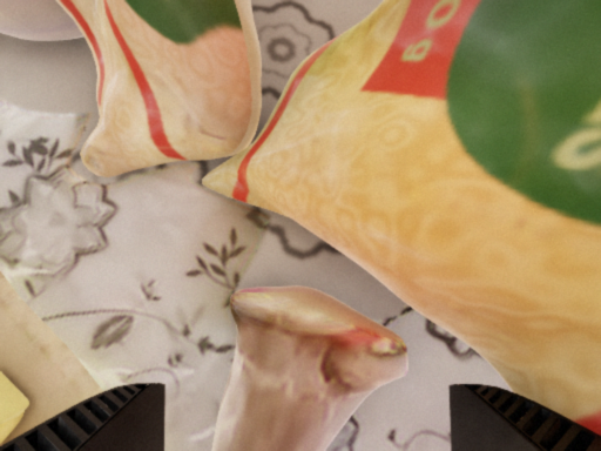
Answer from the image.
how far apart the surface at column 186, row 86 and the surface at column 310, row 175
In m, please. 0.073
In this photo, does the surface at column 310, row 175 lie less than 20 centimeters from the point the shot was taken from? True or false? True.
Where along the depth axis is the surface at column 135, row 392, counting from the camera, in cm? 6.0
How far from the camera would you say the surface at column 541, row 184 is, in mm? 45
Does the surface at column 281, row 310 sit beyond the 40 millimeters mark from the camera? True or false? True.
